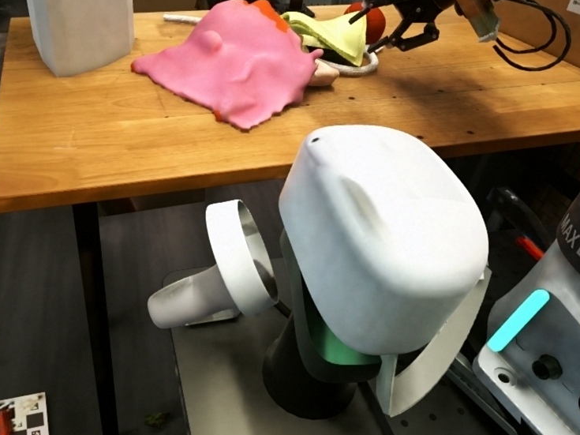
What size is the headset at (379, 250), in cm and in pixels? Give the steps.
Physical size ≈ 17.5 cm
Edge pixels: (325, 382), (424, 144)
Size in pixels = √((424 − 325)² + (382 − 144)²) = 258 px
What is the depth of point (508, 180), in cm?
156.8
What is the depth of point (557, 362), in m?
0.359
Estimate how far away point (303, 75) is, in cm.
73.5
